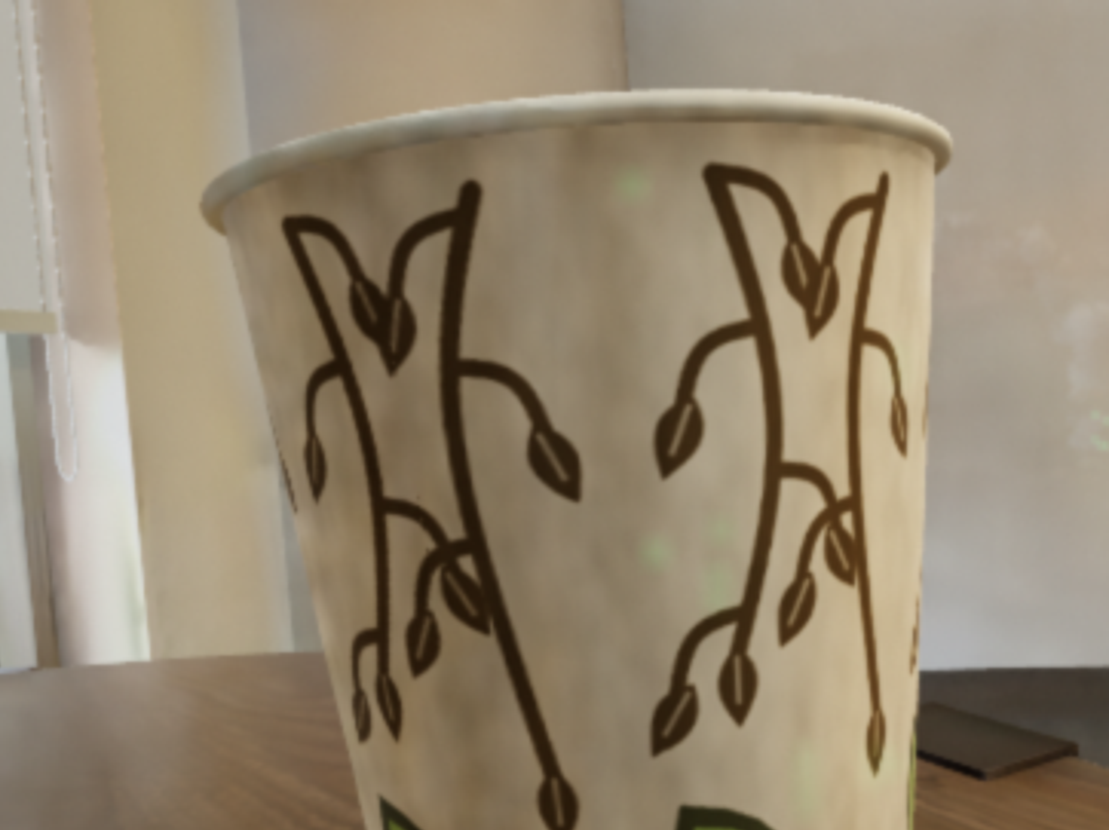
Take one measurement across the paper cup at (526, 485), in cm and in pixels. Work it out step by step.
True size ≈ 6.7 cm
Edges: (285, 485), (924, 485)
Size in pixels = 924 − 285 = 639 px
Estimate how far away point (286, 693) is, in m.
0.39
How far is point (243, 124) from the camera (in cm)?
169.3
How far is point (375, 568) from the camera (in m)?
0.12
